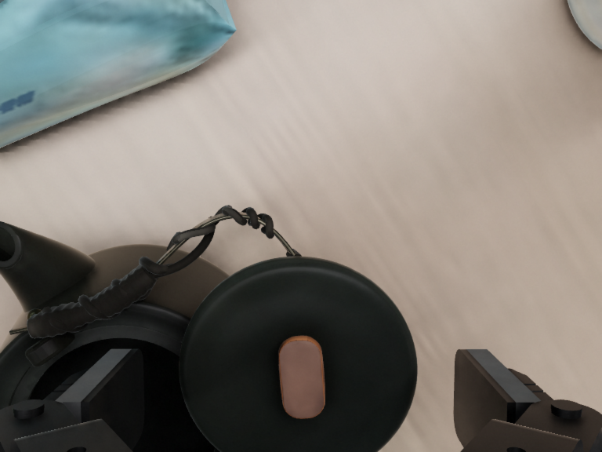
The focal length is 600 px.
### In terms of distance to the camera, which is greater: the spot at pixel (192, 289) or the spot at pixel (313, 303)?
The spot at pixel (192, 289)

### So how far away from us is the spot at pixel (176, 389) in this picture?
22.5 cm

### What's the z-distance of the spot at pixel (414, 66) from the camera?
22.8 cm

